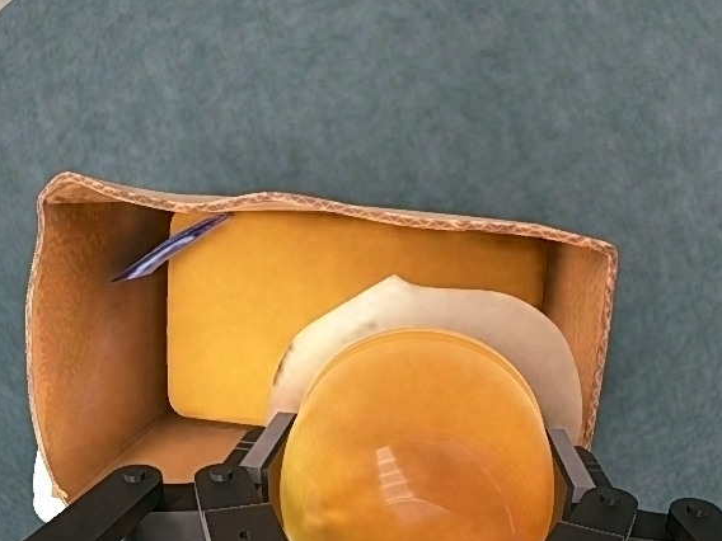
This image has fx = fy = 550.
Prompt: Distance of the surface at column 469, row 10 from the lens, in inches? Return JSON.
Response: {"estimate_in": 12.6}

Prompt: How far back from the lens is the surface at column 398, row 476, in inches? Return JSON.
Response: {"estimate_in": 4.0}

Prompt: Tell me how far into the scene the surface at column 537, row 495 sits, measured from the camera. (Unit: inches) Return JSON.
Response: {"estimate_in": 4.2}

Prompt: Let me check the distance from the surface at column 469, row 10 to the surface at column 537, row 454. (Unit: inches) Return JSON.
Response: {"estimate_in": 11.6}

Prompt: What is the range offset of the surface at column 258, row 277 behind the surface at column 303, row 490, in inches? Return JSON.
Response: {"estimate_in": 7.1}

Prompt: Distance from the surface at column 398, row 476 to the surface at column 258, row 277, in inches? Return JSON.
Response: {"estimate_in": 7.9}

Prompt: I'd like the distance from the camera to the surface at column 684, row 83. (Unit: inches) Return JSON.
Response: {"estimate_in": 11.9}

